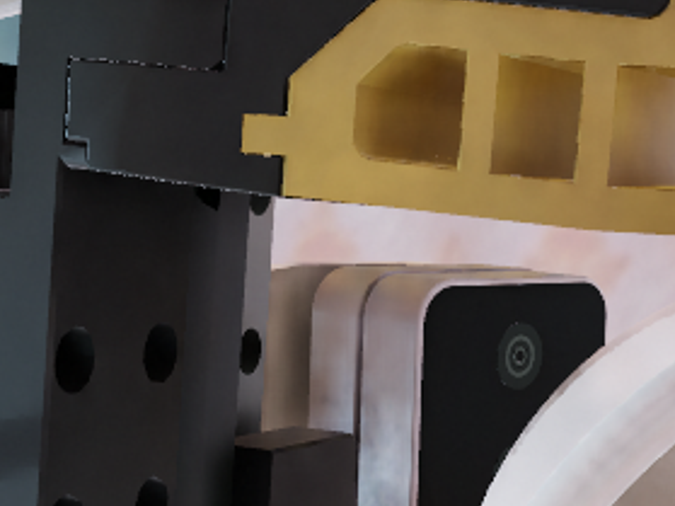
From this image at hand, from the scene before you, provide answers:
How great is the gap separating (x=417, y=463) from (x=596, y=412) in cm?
12.5

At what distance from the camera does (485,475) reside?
0.803 feet

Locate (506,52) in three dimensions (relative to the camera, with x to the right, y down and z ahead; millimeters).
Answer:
(15, -18, 150)

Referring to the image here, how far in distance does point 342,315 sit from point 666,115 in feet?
0.29

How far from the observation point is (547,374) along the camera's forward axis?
25.2 cm

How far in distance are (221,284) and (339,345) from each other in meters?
0.06

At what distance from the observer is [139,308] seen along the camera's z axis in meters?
0.17

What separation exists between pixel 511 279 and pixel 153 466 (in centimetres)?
8.6

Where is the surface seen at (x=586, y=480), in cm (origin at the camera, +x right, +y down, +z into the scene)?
(1.5, 1.4, 10.1)

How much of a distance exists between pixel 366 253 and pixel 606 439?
0.83 meters

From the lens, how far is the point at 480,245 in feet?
3.09

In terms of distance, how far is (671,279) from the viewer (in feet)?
3.13

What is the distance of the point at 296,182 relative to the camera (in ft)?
0.50

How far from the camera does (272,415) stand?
251 millimetres

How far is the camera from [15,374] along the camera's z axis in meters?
0.16

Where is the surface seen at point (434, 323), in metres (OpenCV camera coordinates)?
(0.014, 0.010, 0.236)

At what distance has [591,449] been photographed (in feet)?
0.33
